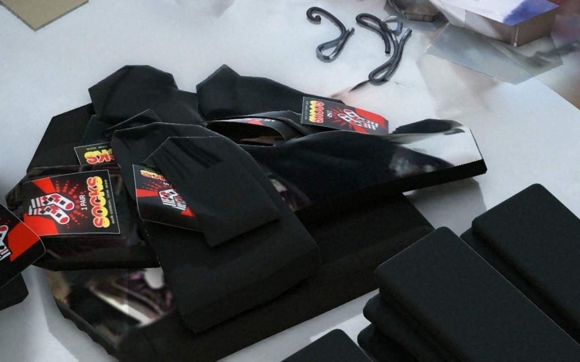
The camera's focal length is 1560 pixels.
How far is the sock hanger at (340, 39) from where the picture was taken, in m?
=> 1.49 m
Estimate how far from the lens the black hooks at (386, 27) is. Report lengths in m.
=> 1.51 m
Give me the range from the camera to the black sock at (331, 175). Report lengths in m.
=> 1.29 m
